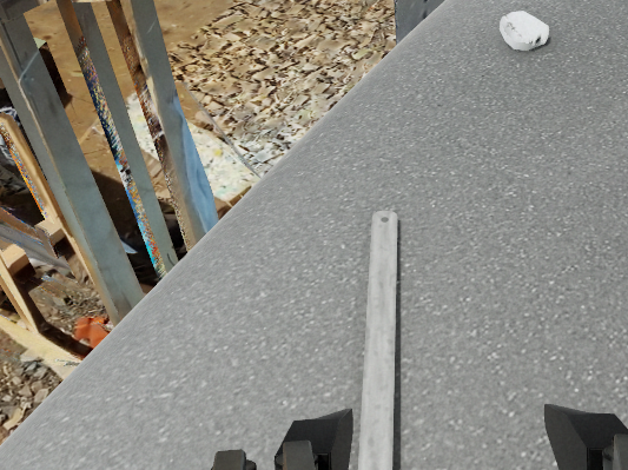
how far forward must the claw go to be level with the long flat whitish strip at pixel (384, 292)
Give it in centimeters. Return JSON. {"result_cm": 13.3}
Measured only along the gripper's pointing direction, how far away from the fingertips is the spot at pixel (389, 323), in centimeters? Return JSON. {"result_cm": 11.8}
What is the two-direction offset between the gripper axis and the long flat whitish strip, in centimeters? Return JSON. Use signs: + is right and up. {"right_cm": -2.4, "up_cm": 1.5}
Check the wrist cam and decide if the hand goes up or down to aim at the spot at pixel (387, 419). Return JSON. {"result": "down"}
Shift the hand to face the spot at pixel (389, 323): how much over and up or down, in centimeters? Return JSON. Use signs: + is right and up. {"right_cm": -2.1, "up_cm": 0.3}
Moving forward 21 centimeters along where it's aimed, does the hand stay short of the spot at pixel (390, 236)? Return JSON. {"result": false}
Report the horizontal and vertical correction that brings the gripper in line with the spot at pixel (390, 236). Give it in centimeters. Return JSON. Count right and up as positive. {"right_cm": -2.2, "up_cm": 4.0}
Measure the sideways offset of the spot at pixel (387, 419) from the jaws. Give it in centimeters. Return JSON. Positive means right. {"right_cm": -2.1}
